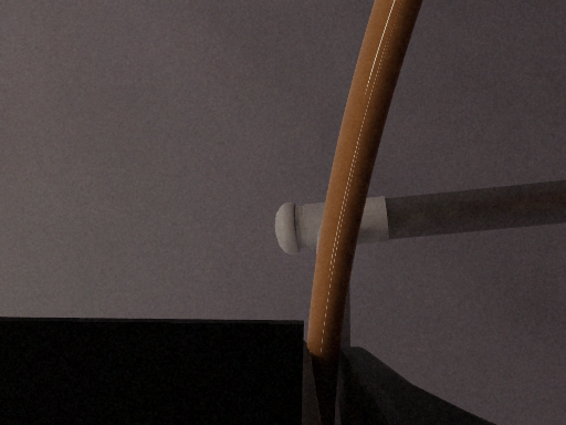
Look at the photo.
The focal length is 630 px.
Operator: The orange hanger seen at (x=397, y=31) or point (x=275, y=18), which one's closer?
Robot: That would be the orange hanger seen at (x=397, y=31).
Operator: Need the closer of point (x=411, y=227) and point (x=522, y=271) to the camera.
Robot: Point (x=411, y=227), by the look of it.
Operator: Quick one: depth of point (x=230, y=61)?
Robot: Close to 65.0 cm.
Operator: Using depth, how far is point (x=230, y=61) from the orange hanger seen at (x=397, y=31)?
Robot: It comes to 57.7 cm.
